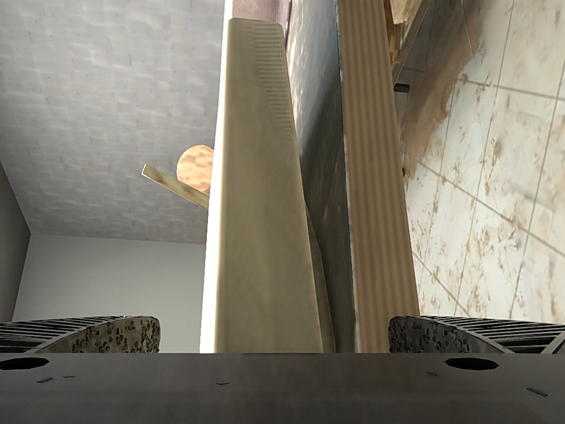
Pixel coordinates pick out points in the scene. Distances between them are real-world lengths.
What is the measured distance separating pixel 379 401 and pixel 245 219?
13.2cm

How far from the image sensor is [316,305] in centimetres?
14.3

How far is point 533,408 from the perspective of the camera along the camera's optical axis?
0.090ft

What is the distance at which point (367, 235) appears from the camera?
0.219 m

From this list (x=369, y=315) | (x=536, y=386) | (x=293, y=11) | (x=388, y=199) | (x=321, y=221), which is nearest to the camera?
(x=536, y=386)

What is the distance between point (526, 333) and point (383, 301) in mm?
94

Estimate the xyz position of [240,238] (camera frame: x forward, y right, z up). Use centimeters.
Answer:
(15.4, -1.0, -0.6)

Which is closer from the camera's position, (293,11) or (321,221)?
(321,221)

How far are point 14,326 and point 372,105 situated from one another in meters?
0.164

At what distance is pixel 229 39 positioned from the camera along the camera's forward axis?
0.787 ft

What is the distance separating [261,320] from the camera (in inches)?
5.31

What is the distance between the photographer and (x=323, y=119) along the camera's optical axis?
284 millimetres

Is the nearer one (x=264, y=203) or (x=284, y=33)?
(x=264, y=203)

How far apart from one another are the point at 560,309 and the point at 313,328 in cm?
201.4

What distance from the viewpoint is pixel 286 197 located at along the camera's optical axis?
169 millimetres

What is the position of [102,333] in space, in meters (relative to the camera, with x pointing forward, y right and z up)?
(0.123, -0.035, -0.023)

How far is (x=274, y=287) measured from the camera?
143mm
